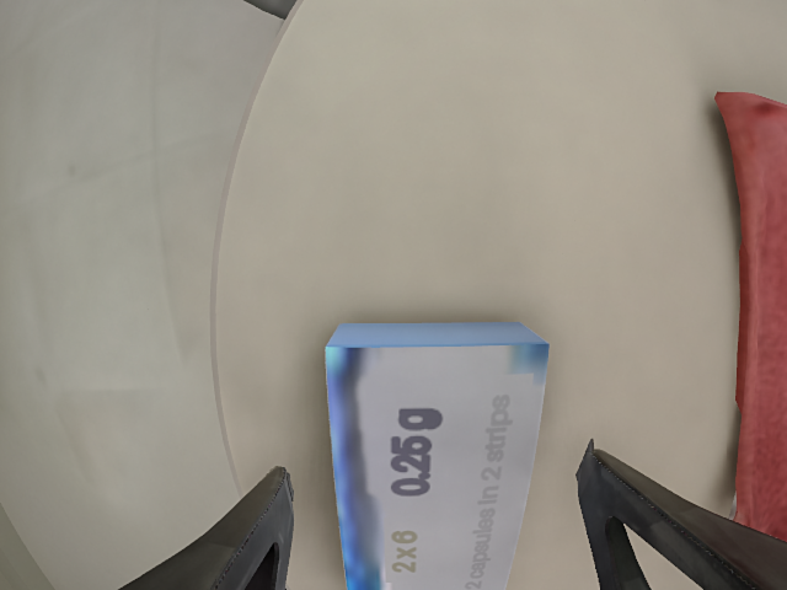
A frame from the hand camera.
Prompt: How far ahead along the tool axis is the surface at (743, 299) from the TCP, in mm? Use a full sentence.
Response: Depth-wise, along the approach, the surface at (743, 299) lies in front of the fingers by 24 mm.

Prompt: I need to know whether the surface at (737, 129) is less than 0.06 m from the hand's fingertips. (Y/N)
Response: N

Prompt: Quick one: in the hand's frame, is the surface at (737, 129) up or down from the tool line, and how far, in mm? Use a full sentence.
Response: The TCP, moving up or down in the gripper's frame to center on the surface at (737, 129), needs to go 96 mm up.

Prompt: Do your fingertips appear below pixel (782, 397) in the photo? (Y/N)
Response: Y.

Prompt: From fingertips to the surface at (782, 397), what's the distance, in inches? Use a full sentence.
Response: The gap from the gripper tips to the surface at (782, 397) is around 5.5 in.

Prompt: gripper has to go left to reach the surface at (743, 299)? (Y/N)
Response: N

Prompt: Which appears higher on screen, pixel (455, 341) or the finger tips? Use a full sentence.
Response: Pixel (455, 341) is higher in the shot.

